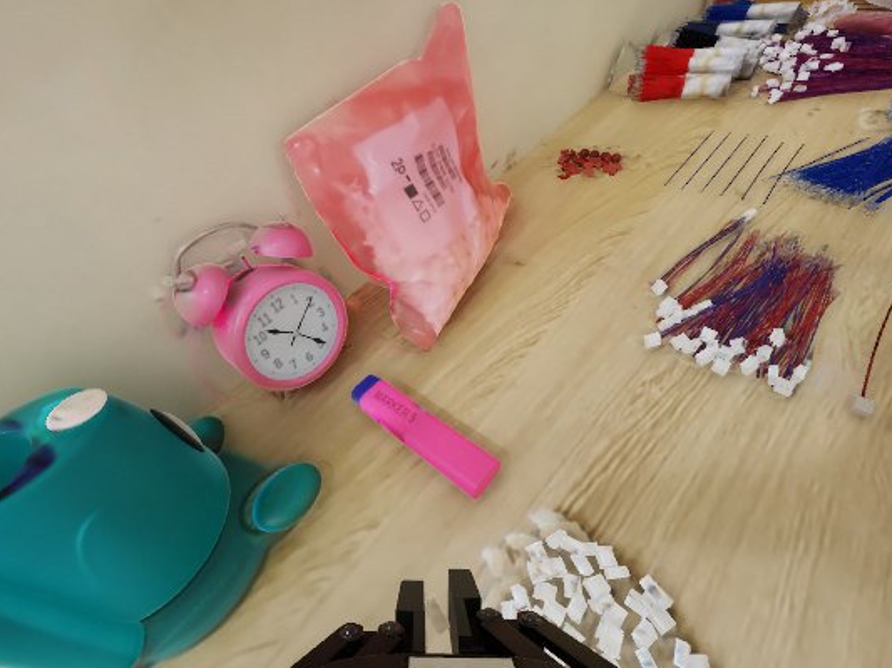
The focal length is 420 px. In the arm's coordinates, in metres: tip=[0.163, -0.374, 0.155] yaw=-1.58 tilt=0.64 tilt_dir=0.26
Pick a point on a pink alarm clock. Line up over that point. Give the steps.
Pink alarm clock: pixel (295, 318)
Going straight down, the gripper lands at: (465, 635)
Gap right in the image ≈ -0.095 m
Gap up in the image ≈ 0.169 m
Image right, in the arm's axes = (cos(yaw), sin(yaw)) = (cos(-1.58), sin(-1.58)) = (-0.009, -1.000)
Image up, in the arm's axes = (-sin(yaw), cos(yaw)) = (1.000, -0.009)
Move = gap right × image right + gap up × image up = -0.095 × (-0.009, -1.000) + 0.169 × (1.000, -0.009) = (0.170, 0.093) m
New position = tip + move = (0.163, -0.374) + (0.170, 0.093) = (0.333, -0.281) m
Length of the move = √(0.170² + 0.093²) = 0.194 m
Lined up before the move (within 0.02 m)? 0.194 ≥ 0.02, so no
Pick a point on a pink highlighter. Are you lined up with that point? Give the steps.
Pink highlighter: pixel (462, 471)
Going straight down, the gripper lands at: (465, 635)
Gap right in the image ≈ 0.006 m
Gap up in the image ≈ 0.072 m
Image right, in the arm's axes = (cos(yaw), sin(yaw)) = (cos(-1.58), sin(-1.58)) = (-0.009, -1.000)
Image up, in the arm's axes = (-sin(yaw), cos(yaw)) = (1.000, -0.009)
Move = gap right × image right + gap up × image up = 0.006 × (-0.009, -1.000) + 0.072 × (1.000, -0.009) = (0.072, -0.007) m
New position = tip + move = (0.163, -0.374) + (0.072, -0.007) = (0.235, -0.381) m
Length of the move = √(0.072² + (-0.007)²) = 0.072 m
Lined up (within 0.02 m)? 0.072 ≥ 0.02, so no
